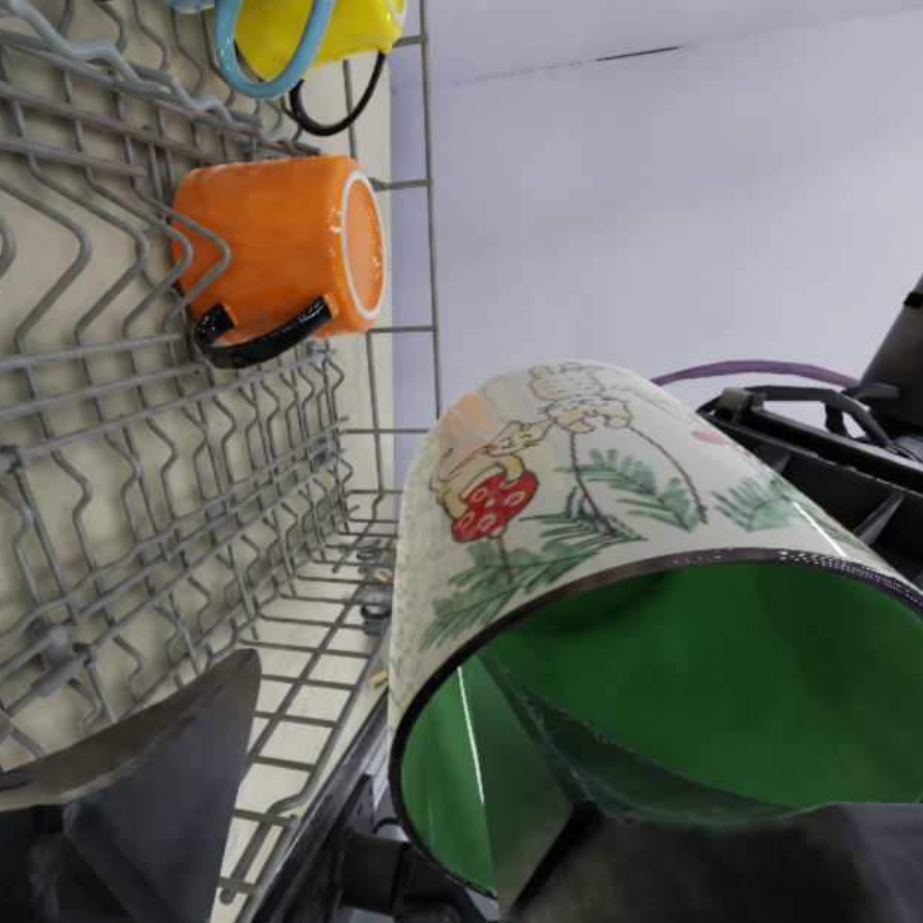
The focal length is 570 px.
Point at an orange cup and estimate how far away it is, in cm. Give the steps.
Pixel: (314, 216)
Opposite edges: (268, 159), (297, 344)
Span in the image = √((297 - 268)² + (344 - 159)²) = 187 px
True span ≈ 9.0 cm
Depth = focal length × true span / span in the image = 570 × 9.0 / 187 = 27.4 cm
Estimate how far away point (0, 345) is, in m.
0.207
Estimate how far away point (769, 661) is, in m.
0.149
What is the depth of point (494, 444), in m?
0.132
